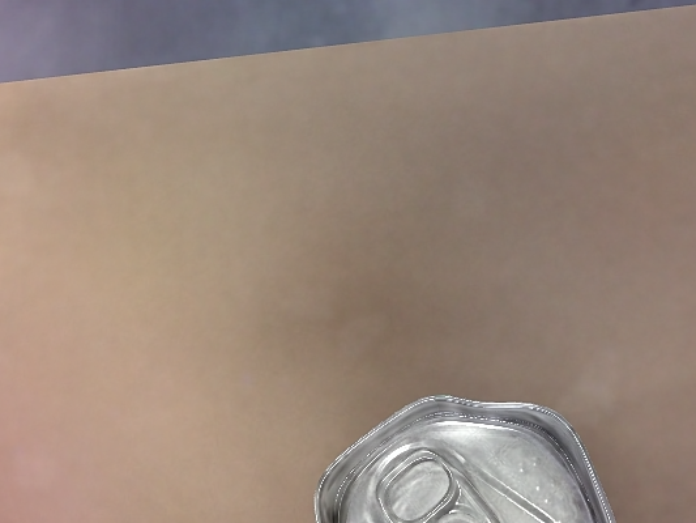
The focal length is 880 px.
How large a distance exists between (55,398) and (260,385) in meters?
0.071

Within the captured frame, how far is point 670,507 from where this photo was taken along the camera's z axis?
0.261m

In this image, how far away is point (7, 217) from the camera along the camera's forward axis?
321 millimetres

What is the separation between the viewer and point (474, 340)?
28.4cm

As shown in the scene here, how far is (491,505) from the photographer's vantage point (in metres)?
0.146

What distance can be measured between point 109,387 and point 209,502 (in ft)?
0.173

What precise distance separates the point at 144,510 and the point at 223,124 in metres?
0.136

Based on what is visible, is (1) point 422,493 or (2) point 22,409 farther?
(2) point 22,409

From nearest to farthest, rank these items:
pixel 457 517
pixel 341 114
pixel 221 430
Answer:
pixel 457 517
pixel 221 430
pixel 341 114

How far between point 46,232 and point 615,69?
0.689 ft

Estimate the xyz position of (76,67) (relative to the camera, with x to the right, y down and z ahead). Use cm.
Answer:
(-42.7, -30.5, 138.5)

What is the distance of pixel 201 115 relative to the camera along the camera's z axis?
1.058 ft

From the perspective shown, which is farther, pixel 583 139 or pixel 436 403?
pixel 583 139

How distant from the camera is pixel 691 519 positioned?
0.259 meters

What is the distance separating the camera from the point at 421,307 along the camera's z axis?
0.290 meters

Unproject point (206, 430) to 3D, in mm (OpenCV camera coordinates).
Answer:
(-46, 55, 288)

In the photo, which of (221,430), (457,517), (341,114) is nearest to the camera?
(457,517)

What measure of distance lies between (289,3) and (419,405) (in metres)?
1.293

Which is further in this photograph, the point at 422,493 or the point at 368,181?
the point at 368,181

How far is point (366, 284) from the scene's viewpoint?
0.295 m

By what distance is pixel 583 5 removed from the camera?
1293mm

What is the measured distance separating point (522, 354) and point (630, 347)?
0.110 feet

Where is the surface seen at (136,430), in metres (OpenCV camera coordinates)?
(-0.070, 0.056, 0.291)
